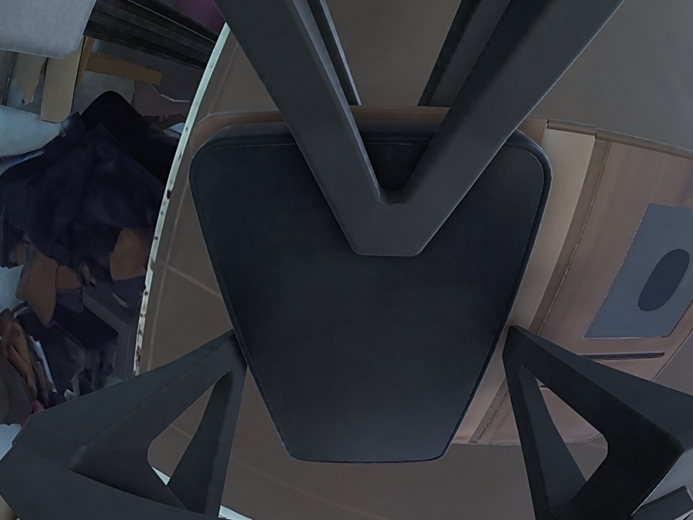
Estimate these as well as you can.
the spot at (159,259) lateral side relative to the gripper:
Left.
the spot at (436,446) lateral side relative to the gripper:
Right.
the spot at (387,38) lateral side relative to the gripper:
Right.
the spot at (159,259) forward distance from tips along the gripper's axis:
23.0 cm.
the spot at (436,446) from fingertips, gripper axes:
3.1 cm to the right / 7.1 cm down / 0.5 cm forward.
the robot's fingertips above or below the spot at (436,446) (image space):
Above.
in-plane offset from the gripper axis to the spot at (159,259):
23.6 cm to the left / 9.5 cm down.
